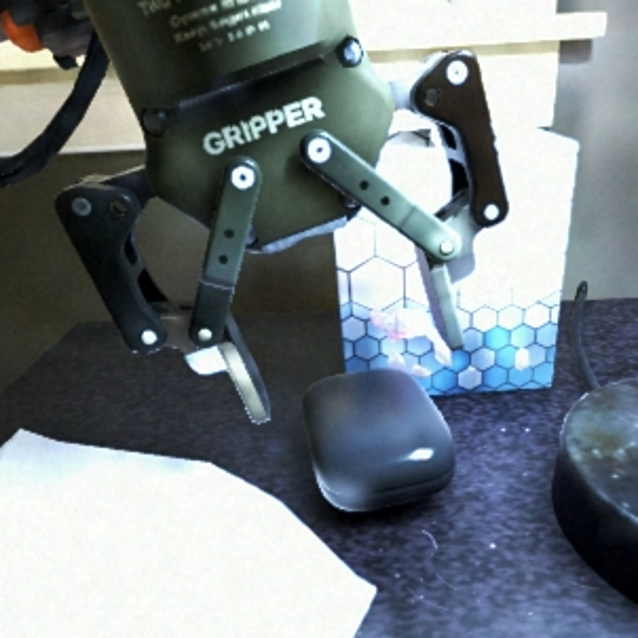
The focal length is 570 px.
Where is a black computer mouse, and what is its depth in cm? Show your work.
Location: (366, 415)
Opposite edges: (310, 450), (445, 424)
Size in pixels = sqrt((445 - 310)^2 + (450 - 424)^2) = 137 px
Physical size ≈ 5.6 cm
Depth = focal length * physical size / size in pixels = 570 * 5.6 / 137 = 23.3 cm
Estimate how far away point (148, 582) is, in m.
0.19
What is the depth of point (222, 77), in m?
0.15
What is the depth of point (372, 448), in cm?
22.2
